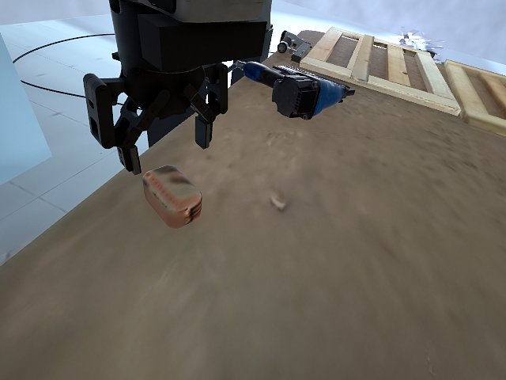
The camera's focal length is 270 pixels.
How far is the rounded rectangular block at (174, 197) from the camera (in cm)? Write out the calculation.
True size ~ 8.7 cm
Endpoints: (151, 170), (194, 220)
Size in the image = sqrt((194 - 151)**2 + (220 - 170)**2) = 66 px
Depth = focal length * true size / size in the image = 270 * 8.7 / 66 = 35.6 cm
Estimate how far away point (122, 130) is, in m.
0.26
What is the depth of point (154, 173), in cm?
34.8
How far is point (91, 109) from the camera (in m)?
0.23
